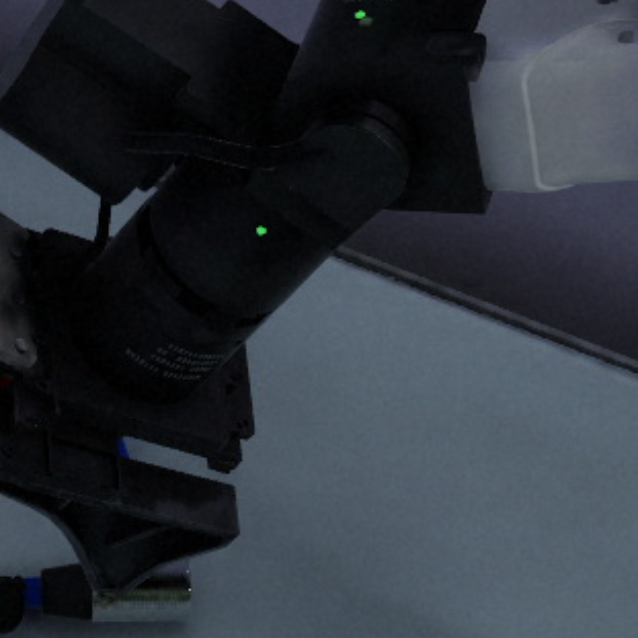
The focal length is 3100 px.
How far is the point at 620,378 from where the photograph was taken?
1398mm

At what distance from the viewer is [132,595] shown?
49.25 inches

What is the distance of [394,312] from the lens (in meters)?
1.417

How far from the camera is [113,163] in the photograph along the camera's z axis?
38.92 inches

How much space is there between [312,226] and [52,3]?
0.117m

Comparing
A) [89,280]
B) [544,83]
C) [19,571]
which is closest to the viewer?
[544,83]

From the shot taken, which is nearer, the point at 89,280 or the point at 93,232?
the point at 89,280

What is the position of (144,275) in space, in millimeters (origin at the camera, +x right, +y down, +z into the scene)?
(-58, -14, 1024)

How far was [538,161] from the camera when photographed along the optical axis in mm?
943

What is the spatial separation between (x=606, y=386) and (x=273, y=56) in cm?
43.7

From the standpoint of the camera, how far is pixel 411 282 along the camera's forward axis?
1.506 meters

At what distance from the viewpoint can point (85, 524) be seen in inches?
43.27

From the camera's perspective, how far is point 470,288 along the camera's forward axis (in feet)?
4.915

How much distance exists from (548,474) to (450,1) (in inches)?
17.32

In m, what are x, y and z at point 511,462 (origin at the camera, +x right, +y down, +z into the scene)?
(0.084, 0.063, 1.354)

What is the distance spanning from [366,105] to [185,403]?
0.566ft

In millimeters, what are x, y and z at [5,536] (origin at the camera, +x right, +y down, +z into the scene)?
(-131, 91, 1297)

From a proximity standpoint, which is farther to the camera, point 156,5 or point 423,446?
point 423,446

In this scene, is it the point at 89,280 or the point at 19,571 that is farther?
the point at 19,571

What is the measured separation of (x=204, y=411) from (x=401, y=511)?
0.271 meters

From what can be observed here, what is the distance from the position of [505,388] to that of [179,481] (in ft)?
1.104

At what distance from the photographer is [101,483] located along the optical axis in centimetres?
105.1

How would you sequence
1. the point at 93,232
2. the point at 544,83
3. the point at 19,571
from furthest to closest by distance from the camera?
1. the point at 93,232
2. the point at 19,571
3. the point at 544,83
